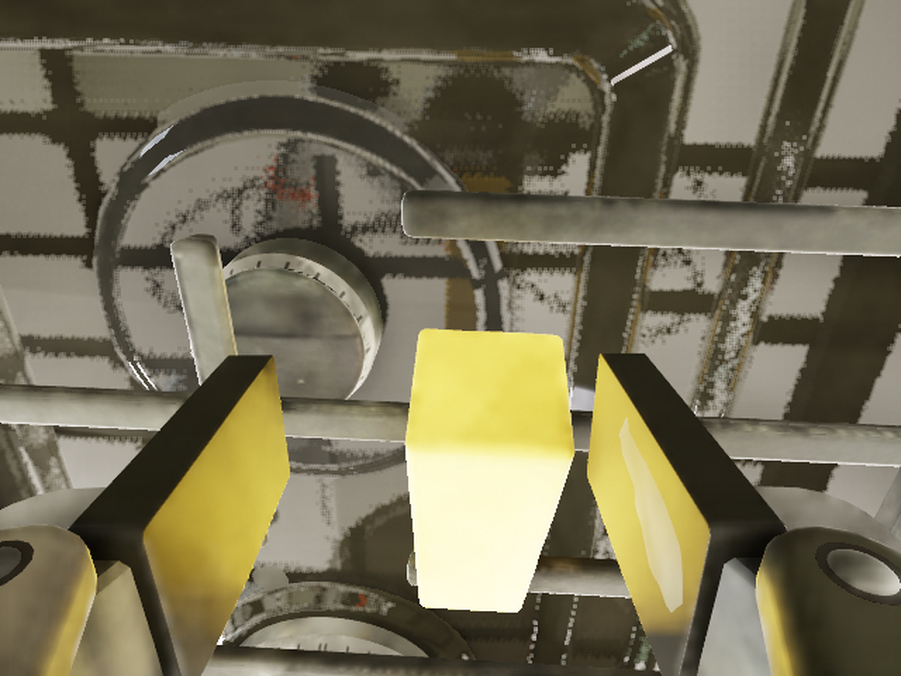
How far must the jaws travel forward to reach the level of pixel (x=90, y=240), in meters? 0.100
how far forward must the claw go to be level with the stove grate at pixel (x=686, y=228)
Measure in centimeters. 2.8
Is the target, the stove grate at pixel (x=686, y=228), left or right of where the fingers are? right
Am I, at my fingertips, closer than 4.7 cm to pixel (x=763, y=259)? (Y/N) N.
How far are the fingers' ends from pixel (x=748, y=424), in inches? 3.2
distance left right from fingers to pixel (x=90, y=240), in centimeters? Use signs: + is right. -11.6
